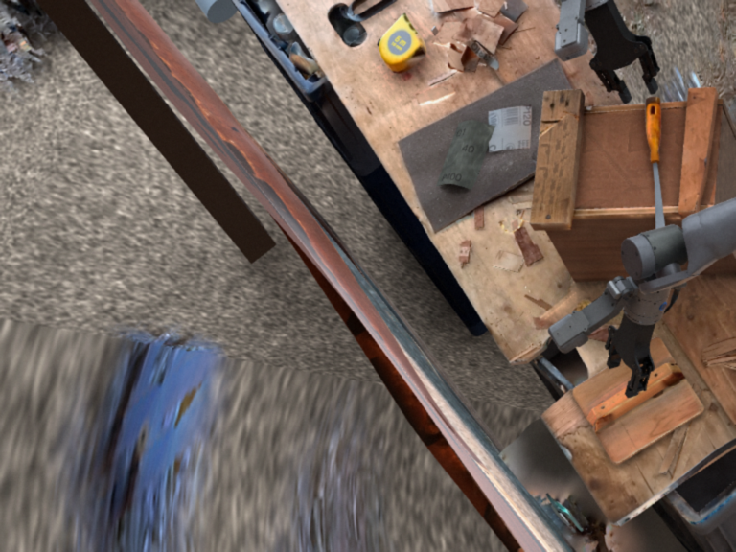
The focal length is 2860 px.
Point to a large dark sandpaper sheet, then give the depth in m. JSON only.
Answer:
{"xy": [452, 199], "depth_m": 4.387}

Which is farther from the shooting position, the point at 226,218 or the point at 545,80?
the point at 226,218

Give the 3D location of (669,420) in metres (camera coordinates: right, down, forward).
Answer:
(0.428, 0.205, 4.059)

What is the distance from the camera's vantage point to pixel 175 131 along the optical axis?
5.223m

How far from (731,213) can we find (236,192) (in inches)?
74.09

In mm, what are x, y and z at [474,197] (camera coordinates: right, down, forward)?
(163, -119, 4367)

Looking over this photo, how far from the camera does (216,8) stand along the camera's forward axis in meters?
5.786

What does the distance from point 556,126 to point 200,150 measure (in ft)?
4.361

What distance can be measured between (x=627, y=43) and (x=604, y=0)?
0.070 m

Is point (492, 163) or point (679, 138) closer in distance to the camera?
point (679, 138)

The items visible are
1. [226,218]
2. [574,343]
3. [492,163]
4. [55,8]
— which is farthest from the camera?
[226,218]

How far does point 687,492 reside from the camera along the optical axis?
413.9cm

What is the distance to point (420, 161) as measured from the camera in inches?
174.92

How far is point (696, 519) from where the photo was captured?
4004 millimetres

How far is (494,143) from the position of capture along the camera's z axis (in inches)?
173.21

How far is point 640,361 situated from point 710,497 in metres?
0.277

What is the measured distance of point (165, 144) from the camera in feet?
17.165

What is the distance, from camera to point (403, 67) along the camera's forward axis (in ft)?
14.799
